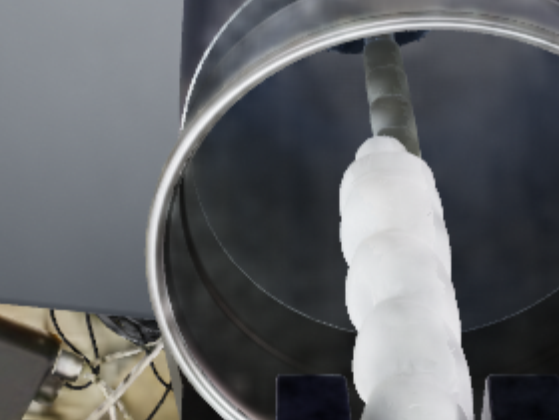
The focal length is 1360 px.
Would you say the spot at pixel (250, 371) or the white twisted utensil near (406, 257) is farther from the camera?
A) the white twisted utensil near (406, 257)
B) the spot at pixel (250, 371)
B)
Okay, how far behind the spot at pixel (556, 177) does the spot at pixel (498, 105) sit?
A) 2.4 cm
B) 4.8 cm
B)
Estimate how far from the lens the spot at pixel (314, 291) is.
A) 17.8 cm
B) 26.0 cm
B)
